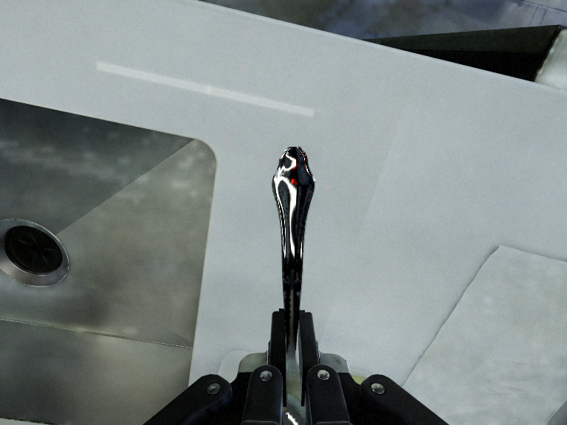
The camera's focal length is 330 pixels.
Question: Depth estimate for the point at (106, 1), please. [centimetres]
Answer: Roughly 20.2 cm.

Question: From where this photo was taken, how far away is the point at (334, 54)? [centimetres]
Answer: 21.4 cm or so.

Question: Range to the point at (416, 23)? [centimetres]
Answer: 95.4 cm.

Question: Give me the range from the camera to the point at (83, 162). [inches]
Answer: Estimated at 16.6 in.

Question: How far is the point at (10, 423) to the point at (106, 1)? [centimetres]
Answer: ~50.3 cm

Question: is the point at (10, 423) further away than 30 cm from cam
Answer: Yes

